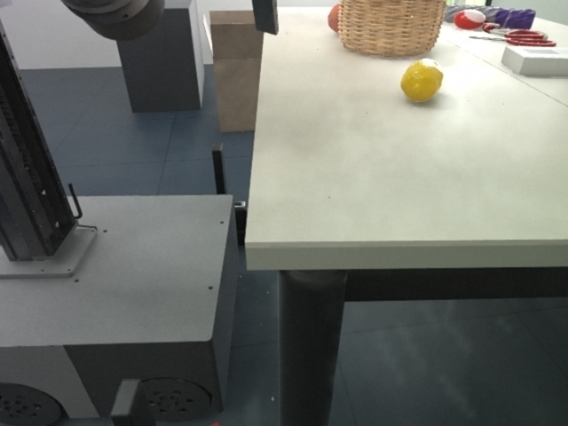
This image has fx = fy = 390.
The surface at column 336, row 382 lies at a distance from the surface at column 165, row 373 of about 45.8 cm.
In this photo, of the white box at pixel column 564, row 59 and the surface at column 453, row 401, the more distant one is the surface at column 453, row 401.
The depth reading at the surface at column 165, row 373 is 83.2 cm.
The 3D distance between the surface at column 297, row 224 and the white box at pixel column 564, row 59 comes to 58.5 cm.
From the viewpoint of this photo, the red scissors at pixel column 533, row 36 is 82.2 cm away.
